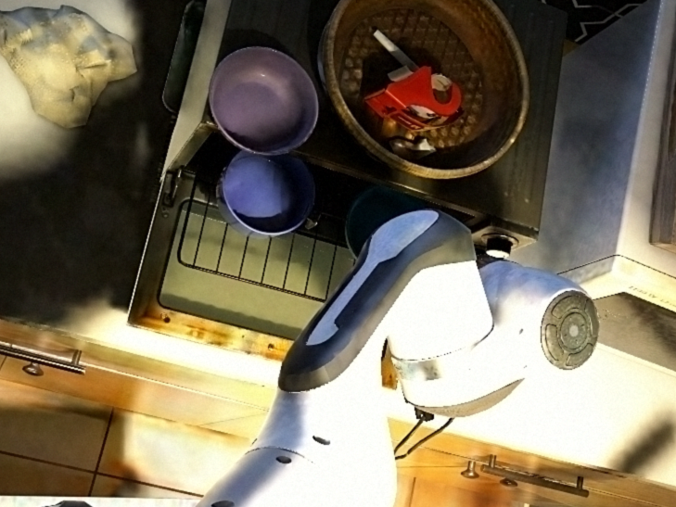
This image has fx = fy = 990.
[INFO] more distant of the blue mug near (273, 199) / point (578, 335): the blue mug near (273, 199)
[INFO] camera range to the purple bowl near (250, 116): 1050 mm
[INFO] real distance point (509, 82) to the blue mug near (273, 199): 308 mm
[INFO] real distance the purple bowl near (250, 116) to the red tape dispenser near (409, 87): 172 mm
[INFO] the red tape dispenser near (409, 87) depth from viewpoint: 1053 mm
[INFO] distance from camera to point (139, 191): 1259 mm
